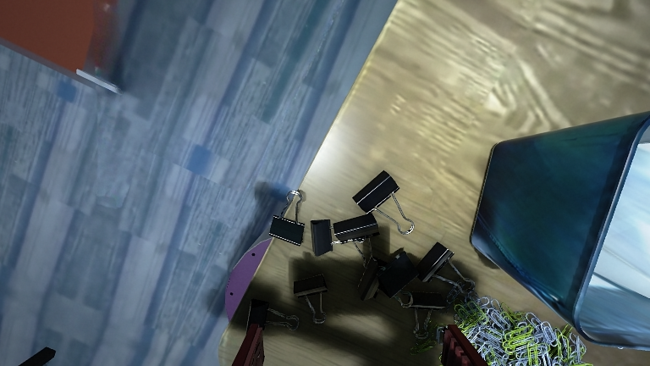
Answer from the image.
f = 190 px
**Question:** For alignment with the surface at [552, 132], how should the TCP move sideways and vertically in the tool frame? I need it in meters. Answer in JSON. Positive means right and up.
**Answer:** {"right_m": 0.144, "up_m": 0.111}

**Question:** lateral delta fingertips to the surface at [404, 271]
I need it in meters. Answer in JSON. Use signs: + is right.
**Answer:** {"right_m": 0.061}

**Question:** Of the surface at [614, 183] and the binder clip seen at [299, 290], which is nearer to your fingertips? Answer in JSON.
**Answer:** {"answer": "binder clip seen at [299, 290]"}

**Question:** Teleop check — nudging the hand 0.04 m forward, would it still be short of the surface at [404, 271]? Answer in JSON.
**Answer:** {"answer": true}

